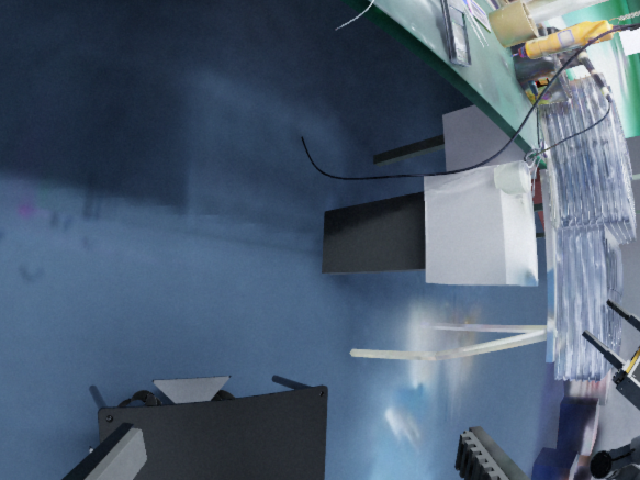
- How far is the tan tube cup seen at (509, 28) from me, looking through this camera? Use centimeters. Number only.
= 65.7
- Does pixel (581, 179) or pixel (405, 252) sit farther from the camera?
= pixel (405, 252)
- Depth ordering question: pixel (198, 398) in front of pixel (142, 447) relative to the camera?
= No
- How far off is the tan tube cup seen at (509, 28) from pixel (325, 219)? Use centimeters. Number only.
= 85.4
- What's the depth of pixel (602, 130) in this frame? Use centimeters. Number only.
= 70.3
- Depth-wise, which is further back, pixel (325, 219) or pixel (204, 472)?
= pixel (325, 219)
